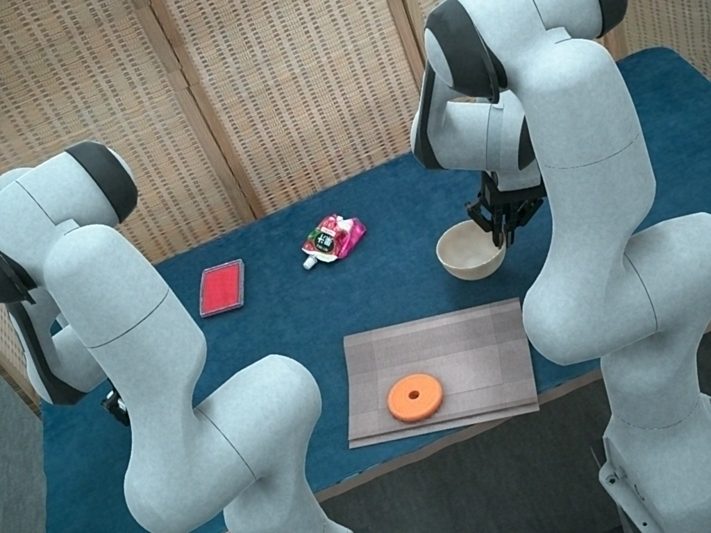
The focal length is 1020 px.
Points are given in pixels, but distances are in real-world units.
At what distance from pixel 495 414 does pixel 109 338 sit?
67.4 centimetres

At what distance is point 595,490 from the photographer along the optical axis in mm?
2193

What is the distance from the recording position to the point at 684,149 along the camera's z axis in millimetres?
1814

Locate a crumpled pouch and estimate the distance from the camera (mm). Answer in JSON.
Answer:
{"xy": [321, 243], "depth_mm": 1918}

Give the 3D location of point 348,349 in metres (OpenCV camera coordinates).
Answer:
(-0.011, 0.137, 1.689)

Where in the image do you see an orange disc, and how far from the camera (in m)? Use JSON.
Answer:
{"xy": [414, 384], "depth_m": 1.607}

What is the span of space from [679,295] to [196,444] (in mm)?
549

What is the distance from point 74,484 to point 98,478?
0.044 m

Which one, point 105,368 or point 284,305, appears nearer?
point 105,368

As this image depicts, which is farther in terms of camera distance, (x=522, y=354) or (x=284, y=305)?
(x=284, y=305)

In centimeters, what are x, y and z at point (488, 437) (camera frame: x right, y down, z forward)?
(30.9, 39.8, 237.9)

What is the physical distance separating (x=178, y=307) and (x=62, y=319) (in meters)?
0.487

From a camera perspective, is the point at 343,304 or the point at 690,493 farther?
the point at 343,304

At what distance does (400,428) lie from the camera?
156.6cm

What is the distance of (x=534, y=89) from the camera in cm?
101.2

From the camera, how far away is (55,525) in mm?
1662

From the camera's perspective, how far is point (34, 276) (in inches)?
43.06

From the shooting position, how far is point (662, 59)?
6.620 feet

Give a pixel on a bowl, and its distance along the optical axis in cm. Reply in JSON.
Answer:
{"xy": [464, 261], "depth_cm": 174.6}

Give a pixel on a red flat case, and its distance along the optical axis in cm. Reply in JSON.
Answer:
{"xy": [214, 302], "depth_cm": 191.1}

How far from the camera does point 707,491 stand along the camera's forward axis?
124.2 cm

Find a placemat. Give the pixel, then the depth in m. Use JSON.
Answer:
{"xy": [476, 357], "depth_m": 1.621}
